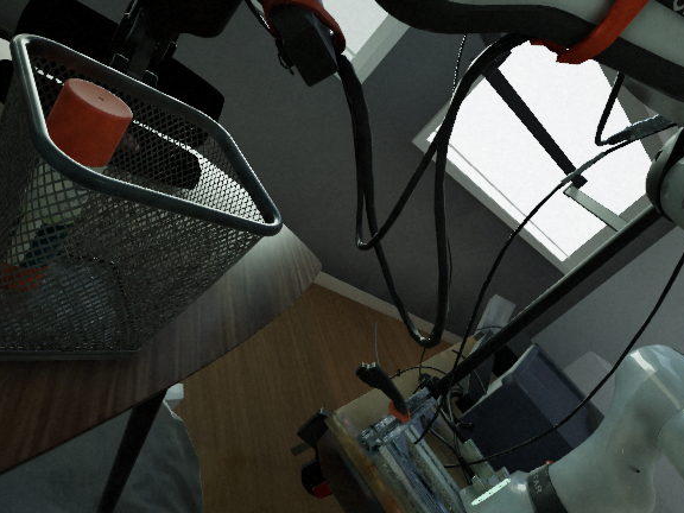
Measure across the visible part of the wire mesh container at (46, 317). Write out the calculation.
Physical size ~ 13.4 cm
Edge pixels: (101, 359), (155, 89)
Size in pixels = sqrt((155 - 101)**2 + (359 - 89)**2) = 275 px
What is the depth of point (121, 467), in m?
0.539
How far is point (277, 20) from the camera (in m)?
0.282
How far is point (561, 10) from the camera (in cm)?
21.0
